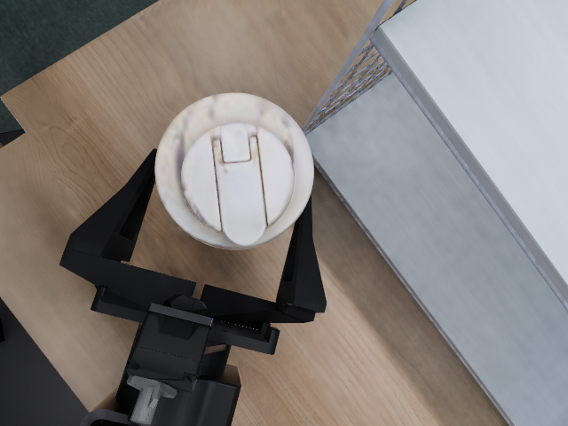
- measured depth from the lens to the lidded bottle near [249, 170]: 0.191 metres
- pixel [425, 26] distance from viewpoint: 0.181 metres
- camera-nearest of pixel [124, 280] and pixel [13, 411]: Pixel [124, 280]
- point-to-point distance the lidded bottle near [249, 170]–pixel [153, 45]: 0.250 metres
